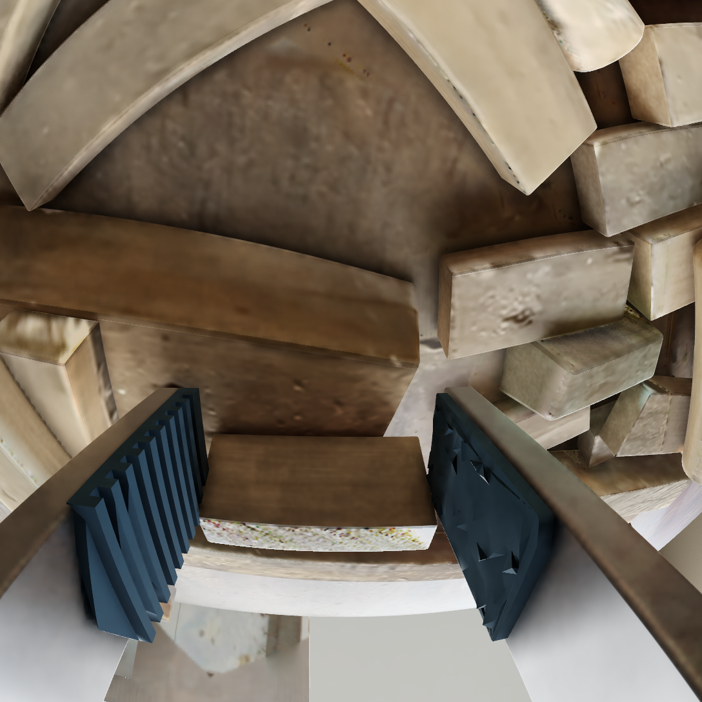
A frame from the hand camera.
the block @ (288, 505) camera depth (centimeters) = 6.9
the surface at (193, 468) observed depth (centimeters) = 6.6
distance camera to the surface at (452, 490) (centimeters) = 6.1
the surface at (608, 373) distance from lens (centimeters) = 7.8
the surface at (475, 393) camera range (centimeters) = 7.1
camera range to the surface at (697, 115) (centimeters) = 4.8
